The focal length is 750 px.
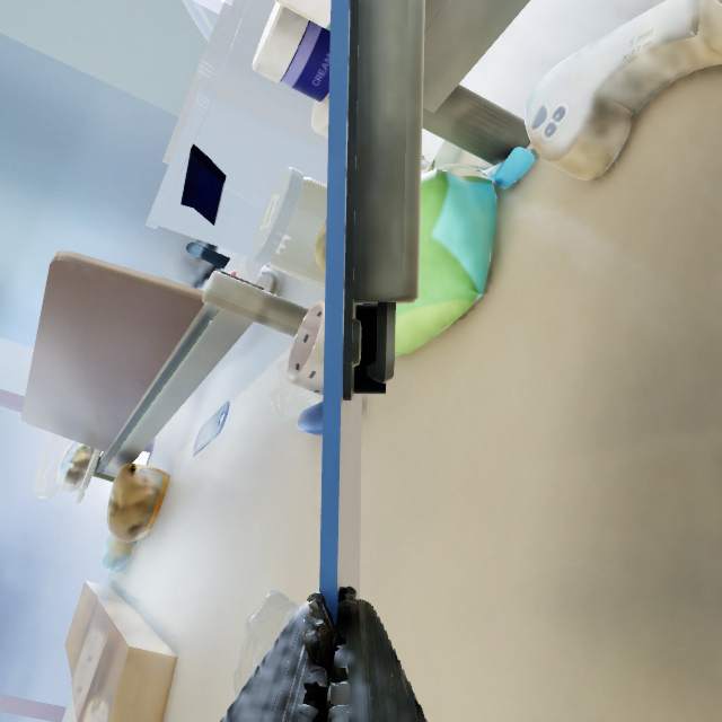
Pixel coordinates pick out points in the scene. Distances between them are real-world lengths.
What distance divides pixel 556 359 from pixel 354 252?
1.131ft

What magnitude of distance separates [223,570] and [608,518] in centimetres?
65.0

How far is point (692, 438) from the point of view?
1.003ft

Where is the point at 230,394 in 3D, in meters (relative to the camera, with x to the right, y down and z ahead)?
(-0.218, 0.056, 1.258)

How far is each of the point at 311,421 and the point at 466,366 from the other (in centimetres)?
24.5

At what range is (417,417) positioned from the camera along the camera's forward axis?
1.811 feet

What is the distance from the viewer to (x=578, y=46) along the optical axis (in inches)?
20.87

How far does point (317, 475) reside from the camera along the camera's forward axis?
0.71 metres

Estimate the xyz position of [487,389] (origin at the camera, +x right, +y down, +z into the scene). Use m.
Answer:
(0.080, 0.018, 0.473)

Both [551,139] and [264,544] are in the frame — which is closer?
[551,139]

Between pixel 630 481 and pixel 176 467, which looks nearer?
pixel 630 481

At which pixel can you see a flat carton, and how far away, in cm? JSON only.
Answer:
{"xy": [134, 668], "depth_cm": 91.6}

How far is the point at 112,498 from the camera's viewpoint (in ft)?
4.99

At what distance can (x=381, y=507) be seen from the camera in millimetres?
554

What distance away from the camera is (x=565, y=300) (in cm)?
42.8

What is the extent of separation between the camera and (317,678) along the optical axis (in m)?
0.07

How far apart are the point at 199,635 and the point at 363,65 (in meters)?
0.90

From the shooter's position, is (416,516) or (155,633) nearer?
(416,516)

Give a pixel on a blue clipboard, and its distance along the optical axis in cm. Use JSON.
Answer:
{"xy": [373, 252], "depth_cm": 8.9}
